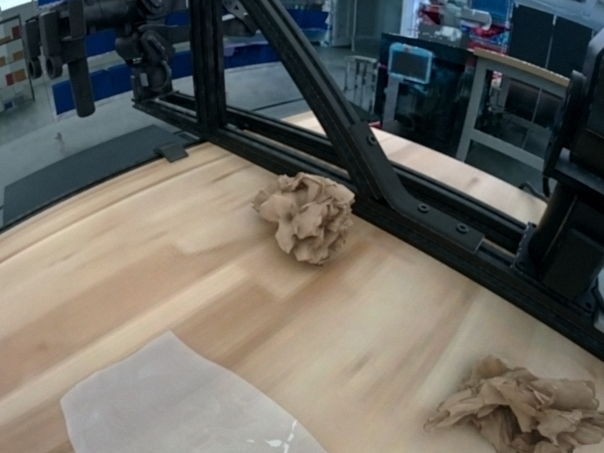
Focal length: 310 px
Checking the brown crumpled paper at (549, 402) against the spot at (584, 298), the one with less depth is the brown crumpled paper at (549, 402).
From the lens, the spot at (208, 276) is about 182 mm away.
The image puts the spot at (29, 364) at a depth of 115 mm.
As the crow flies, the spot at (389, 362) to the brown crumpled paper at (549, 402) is 79 mm.
